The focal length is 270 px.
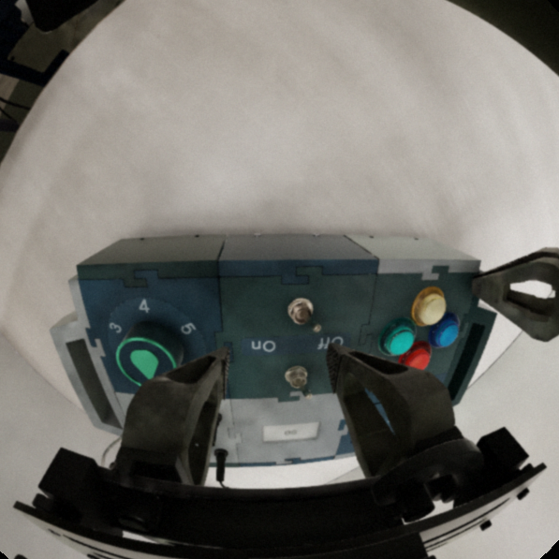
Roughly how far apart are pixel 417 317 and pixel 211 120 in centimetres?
23.1

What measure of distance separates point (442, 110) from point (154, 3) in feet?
1.043

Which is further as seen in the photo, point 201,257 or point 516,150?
point 516,150

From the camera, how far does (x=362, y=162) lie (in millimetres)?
223

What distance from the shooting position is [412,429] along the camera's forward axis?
0.222 ft

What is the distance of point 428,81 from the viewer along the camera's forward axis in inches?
7.70

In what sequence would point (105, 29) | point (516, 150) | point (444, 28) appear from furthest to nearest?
point (516, 150), point (444, 28), point (105, 29)

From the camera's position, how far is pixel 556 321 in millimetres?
96

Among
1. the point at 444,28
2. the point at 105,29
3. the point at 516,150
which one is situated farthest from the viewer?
the point at 516,150

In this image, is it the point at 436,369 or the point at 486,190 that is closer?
the point at 436,369

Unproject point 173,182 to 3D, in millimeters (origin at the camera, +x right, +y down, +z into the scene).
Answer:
(-93, -86, 212)

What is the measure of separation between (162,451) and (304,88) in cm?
26.2

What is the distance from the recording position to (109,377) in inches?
6.89

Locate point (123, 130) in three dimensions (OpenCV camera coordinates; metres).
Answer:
(-0.142, -0.135, 0.188)

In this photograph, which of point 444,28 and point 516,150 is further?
point 516,150

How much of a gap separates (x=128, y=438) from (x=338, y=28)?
325 millimetres

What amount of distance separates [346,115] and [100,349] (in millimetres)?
284

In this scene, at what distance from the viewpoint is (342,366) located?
122 millimetres

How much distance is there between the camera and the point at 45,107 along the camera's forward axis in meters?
0.160

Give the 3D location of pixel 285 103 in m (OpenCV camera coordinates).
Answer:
(0.006, -0.153, 0.198)

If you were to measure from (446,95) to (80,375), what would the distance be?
0.452m

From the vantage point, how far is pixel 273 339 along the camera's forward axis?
17.5 cm

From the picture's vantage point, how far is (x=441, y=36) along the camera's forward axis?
6.82 inches
